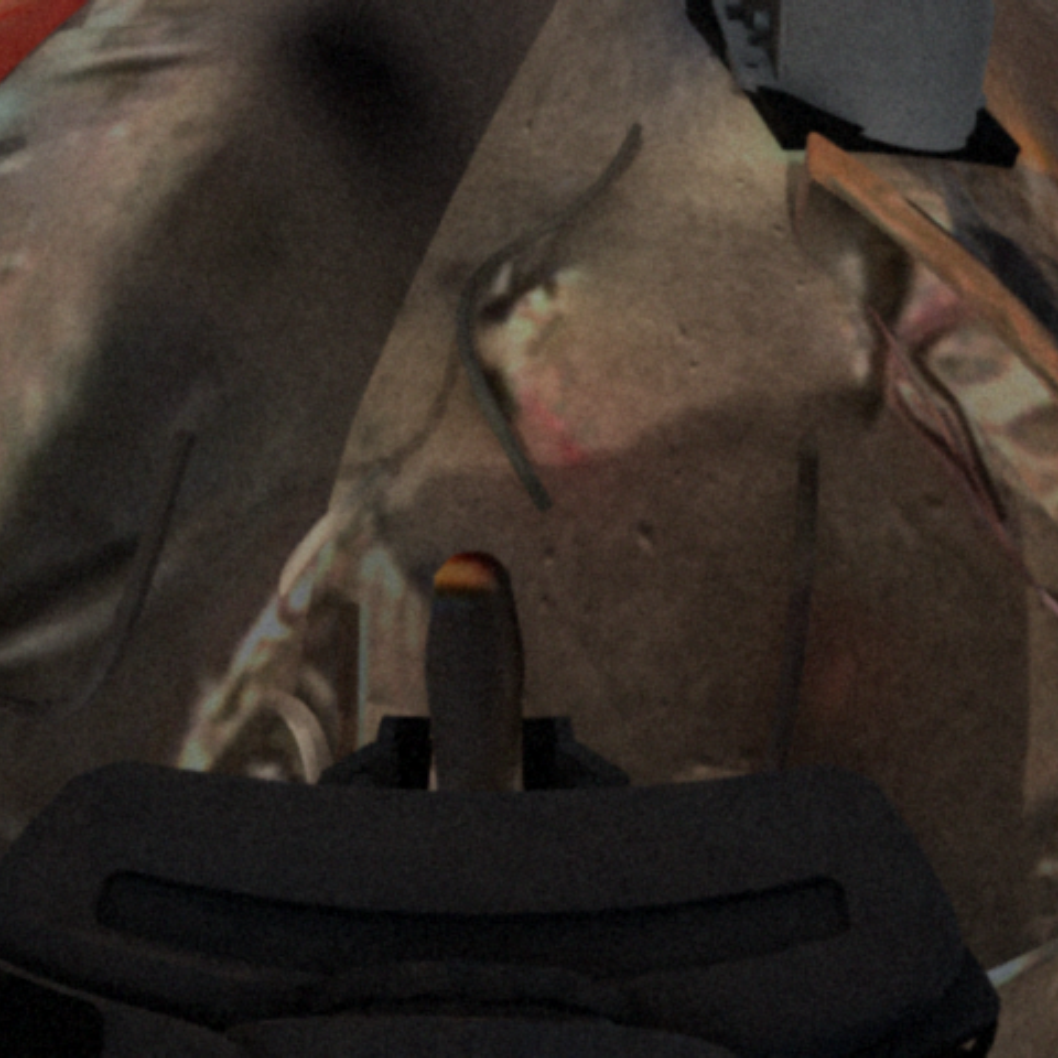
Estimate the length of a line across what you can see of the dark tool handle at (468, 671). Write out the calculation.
Physical size ≈ 3.0 cm
Edge pixels: (423, 671), (524, 671)
Size in the image = 524 - 423 = 101 px
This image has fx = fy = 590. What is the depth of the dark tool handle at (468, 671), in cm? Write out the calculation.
Distance = focal length × physical size / size in the image = 590 × 3.0 / 101 = 17.5 cm
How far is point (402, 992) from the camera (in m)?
0.062
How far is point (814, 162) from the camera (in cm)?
19.1
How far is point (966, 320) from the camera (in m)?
0.160
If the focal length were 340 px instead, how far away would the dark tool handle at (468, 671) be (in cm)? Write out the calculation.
Distance = focal length × physical size / size in the image = 340 × 3.0 / 101 = 10.1 cm
